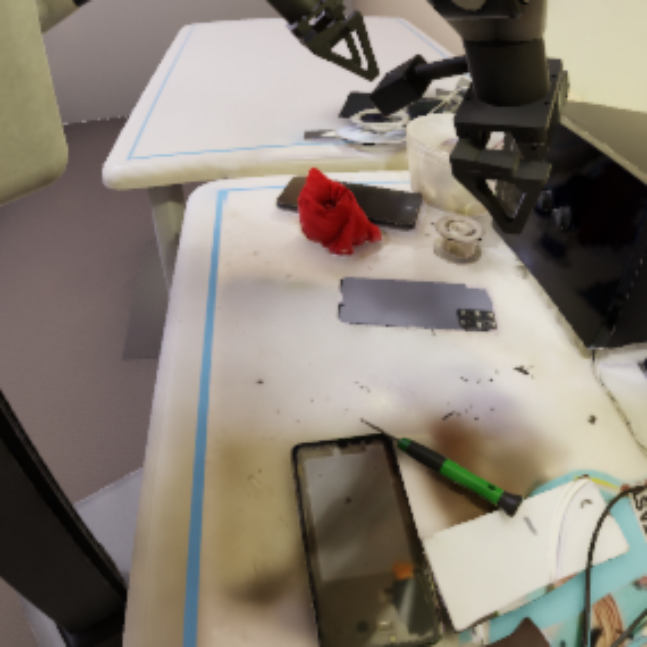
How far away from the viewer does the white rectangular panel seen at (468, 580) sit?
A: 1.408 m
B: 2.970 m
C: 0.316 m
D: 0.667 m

C

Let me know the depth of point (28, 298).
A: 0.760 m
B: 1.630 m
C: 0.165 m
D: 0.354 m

B

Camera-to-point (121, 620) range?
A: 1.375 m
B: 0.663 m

B

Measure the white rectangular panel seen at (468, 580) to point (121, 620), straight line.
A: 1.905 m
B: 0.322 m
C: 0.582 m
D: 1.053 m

C

